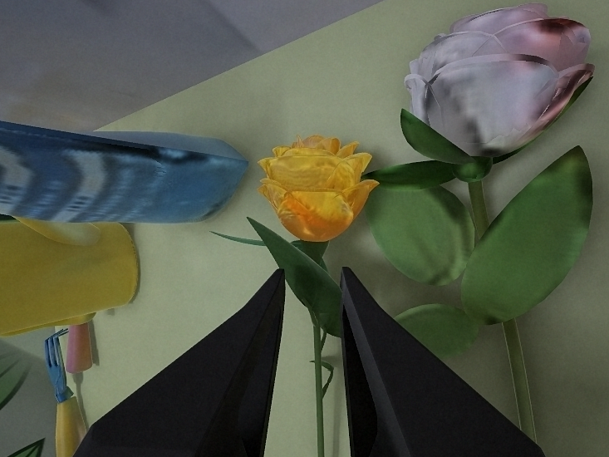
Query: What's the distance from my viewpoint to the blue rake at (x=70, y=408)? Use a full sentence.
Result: Relative to the camera, the blue rake at (x=70, y=408) sits at a depth of 408 millimetres.
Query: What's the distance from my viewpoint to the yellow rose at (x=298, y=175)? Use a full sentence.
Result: Relative to the camera, the yellow rose at (x=298, y=175) sits at a depth of 101 millimetres.
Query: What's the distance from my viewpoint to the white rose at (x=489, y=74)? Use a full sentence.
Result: Relative to the camera, the white rose at (x=489, y=74) sits at a depth of 70 millimetres.
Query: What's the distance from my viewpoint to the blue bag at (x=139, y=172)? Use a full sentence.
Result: Relative to the camera, the blue bag at (x=139, y=172) sits at a depth of 133 millimetres.
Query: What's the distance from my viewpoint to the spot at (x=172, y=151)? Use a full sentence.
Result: Relative to the camera, the spot at (x=172, y=151) sits at a depth of 134 millimetres.
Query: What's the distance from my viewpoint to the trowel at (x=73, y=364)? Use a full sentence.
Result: Relative to the camera, the trowel at (x=73, y=364) sits at a depth of 349 millimetres.
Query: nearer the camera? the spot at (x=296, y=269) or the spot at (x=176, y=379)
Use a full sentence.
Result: In the depth comparison of the spot at (x=296, y=269) and the spot at (x=176, y=379), the closer one is the spot at (x=176, y=379).
